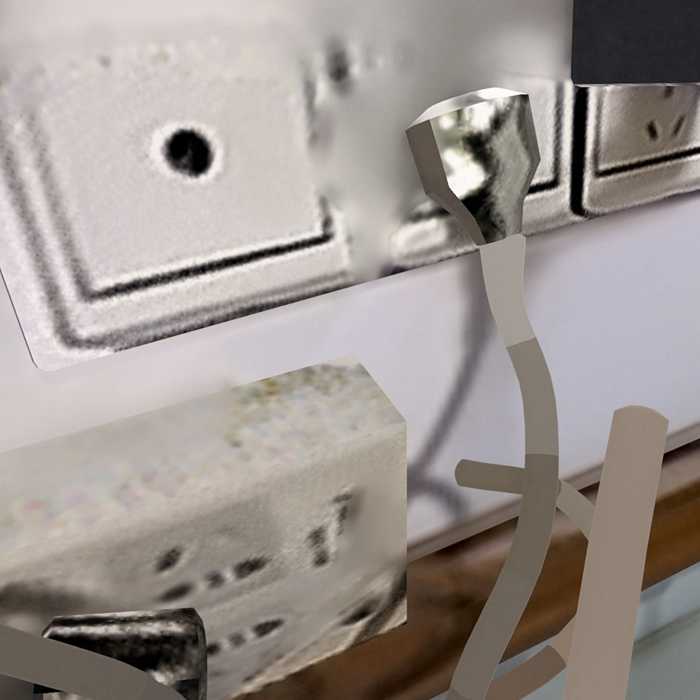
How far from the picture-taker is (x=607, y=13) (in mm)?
191

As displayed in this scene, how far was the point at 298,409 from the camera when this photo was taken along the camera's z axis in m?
0.17

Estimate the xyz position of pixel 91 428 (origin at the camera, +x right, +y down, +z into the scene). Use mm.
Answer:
(-64, 20, 166)

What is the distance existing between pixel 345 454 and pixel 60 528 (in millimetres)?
65

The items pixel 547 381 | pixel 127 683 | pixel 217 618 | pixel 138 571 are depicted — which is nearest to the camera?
pixel 127 683

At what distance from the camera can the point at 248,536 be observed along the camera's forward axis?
0.541 feet

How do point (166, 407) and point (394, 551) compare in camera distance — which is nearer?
point (166, 407)

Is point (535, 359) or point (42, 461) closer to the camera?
point (42, 461)

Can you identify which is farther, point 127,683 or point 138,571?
point 138,571

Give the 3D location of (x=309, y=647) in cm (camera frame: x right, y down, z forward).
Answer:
(-1.2, 9.2, 20.6)

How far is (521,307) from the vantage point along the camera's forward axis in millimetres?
202

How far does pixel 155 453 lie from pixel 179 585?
34 mm

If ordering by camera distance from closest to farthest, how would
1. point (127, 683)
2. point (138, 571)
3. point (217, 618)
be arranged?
point (127, 683) → point (138, 571) → point (217, 618)

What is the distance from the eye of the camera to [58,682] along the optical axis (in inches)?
5.09

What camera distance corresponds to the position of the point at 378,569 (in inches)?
7.80

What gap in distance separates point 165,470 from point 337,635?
91mm

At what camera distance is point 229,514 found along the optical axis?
0.518ft

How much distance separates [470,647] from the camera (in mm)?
189

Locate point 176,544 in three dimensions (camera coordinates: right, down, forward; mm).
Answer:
(-41, 46, 156)

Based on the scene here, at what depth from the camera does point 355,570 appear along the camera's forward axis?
0.634 feet

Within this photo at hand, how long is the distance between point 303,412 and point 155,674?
0.219ft
